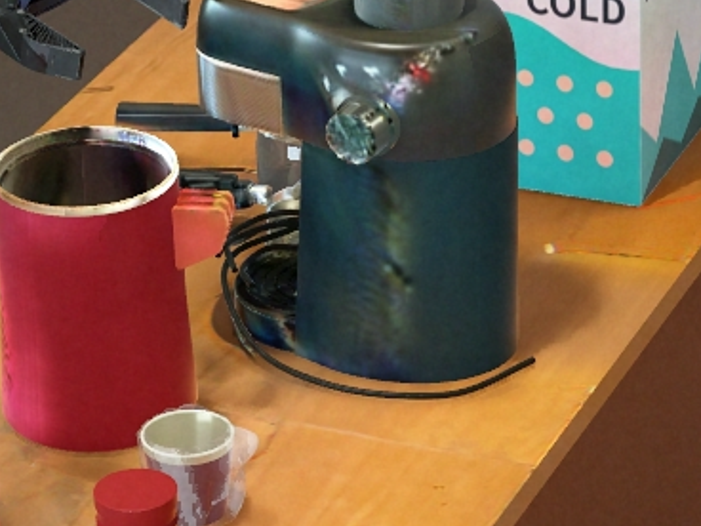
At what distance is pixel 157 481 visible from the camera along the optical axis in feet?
9.300

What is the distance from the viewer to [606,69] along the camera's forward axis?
3.283 m

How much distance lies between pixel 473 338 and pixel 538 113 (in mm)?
303

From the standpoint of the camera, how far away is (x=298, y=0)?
304.7 cm

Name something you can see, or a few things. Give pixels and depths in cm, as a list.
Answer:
- coffee machine (399,222): 303.2 cm
- small cup (200,435): 294.3 cm

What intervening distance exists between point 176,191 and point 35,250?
0.109 meters

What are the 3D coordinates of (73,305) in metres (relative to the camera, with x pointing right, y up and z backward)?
(-0.192, -0.030, -2.963)

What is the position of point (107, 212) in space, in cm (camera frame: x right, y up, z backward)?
(-16.7, 3.5, -293.3)

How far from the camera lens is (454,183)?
3.020 m

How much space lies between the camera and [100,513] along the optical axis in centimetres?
281.8

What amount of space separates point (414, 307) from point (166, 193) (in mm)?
214

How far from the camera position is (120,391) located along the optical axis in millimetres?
2995

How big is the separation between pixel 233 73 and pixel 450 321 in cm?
23.6

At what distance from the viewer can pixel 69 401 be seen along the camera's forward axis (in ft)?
9.830

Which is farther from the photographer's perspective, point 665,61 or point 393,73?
point 665,61

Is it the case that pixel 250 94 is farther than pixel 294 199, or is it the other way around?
pixel 294 199

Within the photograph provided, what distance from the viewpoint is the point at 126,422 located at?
3005mm

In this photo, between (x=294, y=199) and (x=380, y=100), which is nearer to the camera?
(x=380, y=100)
